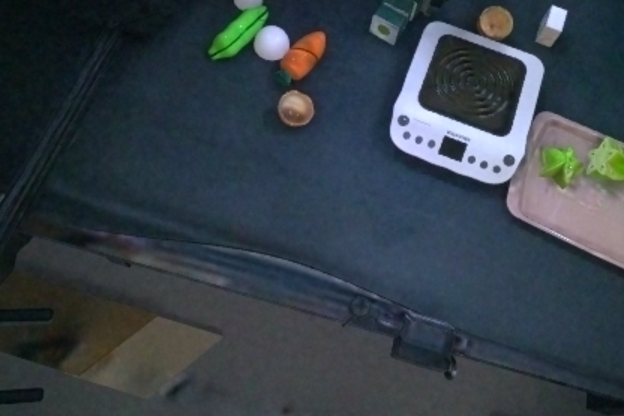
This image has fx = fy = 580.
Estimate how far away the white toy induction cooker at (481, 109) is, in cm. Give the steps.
Real size ≈ 15.2 cm
Edge pixels: (404, 82), (529, 127)
Apparent size = √((529 − 404)² + (127 − 82)²) = 133 px
Distance from the camera = focal length × real size / apparent size = 580 × 15.2 / 133 = 66.3 cm
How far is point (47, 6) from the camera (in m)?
0.675
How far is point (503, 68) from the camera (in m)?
0.695
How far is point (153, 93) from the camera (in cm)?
67.0
